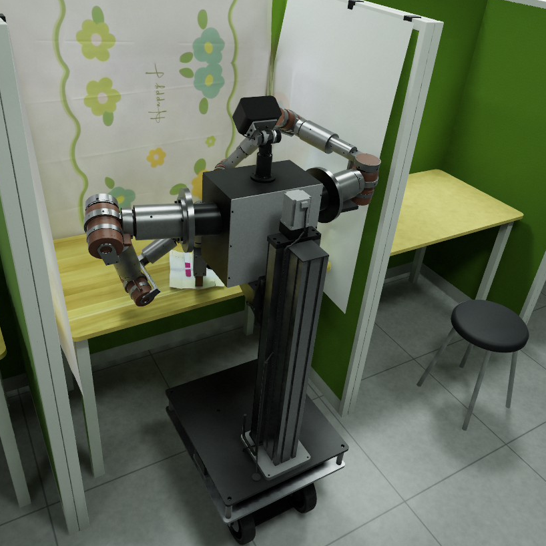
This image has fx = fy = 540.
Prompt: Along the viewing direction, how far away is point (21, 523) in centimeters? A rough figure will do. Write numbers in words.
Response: One hundred ninety-seven centimetres.

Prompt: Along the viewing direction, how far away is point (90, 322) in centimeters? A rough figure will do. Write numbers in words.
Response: One hundred seventy-six centimetres.

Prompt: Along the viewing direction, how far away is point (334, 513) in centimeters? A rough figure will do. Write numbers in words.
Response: Two hundred nine centimetres.

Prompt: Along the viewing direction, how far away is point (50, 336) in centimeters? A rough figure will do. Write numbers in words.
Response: One hundred forty-seven centimetres.

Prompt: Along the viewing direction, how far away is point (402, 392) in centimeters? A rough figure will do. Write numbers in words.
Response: Two hundred sixty-four centimetres.

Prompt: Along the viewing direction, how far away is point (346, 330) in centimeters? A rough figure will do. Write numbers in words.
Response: Two hundred twenty-eight centimetres.

